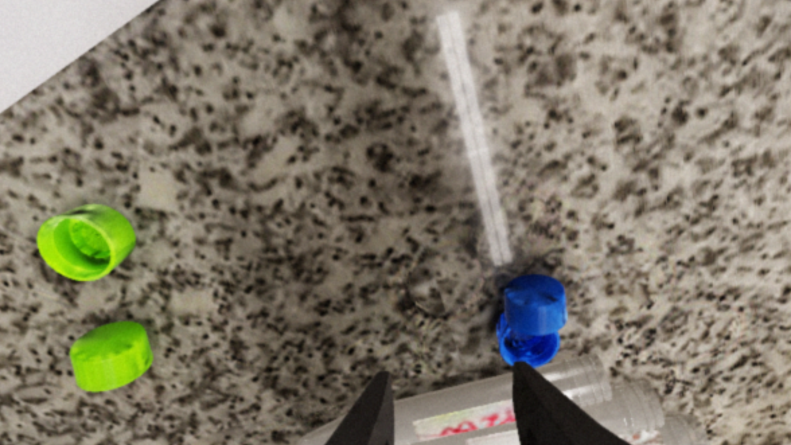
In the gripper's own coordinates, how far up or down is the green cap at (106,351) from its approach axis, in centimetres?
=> 1.2 down
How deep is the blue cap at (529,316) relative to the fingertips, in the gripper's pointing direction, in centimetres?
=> 2.8
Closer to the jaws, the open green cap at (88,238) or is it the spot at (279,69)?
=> spot at (279,69)
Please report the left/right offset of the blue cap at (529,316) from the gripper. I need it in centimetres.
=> 2.6 to the right
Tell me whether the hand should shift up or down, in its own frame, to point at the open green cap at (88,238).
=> up
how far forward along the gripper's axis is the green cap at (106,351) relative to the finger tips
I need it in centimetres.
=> 3.2
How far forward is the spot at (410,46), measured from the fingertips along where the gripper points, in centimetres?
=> 4.8
